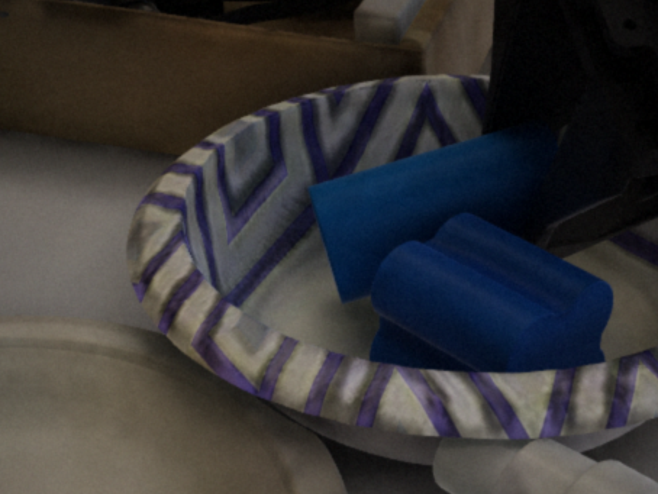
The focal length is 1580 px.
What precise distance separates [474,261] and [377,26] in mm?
101

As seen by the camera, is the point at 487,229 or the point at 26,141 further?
the point at 26,141

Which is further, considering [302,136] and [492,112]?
[302,136]

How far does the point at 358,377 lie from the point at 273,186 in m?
0.10

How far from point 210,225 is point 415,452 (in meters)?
0.08

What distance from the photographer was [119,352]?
13.89 inches

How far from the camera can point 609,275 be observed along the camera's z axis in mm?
399

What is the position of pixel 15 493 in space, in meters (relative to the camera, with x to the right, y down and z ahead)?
(-0.066, 0.052, 0.333)

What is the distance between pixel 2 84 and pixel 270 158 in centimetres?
10.5

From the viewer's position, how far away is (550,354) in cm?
33.3

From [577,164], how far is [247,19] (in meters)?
0.21

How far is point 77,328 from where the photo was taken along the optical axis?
0.36 metres

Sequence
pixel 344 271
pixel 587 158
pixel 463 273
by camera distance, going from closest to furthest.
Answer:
pixel 587 158, pixel 463 273, pixel 344 271

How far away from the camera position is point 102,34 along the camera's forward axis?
0.44m

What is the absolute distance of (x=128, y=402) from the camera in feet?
1.15

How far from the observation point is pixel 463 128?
414 mm

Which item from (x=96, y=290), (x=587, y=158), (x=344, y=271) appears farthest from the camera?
(x=96, y=290)

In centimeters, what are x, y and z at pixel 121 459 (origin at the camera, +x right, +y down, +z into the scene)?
(-4.5, 4.6, 34.1)

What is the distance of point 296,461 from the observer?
0.32 m

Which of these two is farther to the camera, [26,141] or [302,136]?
[26,141]

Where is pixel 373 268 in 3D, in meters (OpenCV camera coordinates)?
(0.010, 0.005, 0.368)

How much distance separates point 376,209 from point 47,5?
0.430ft

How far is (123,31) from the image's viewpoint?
17.32 inches
